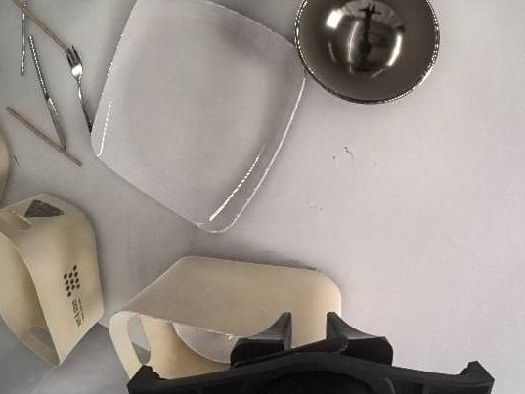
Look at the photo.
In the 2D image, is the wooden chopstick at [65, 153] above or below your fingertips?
Above.

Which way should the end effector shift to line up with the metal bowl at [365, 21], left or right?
Right.

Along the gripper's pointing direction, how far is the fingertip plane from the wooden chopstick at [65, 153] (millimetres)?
Roughly 193 millimeters.

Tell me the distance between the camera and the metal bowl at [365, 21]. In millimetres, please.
Roughly 274 millimeters.

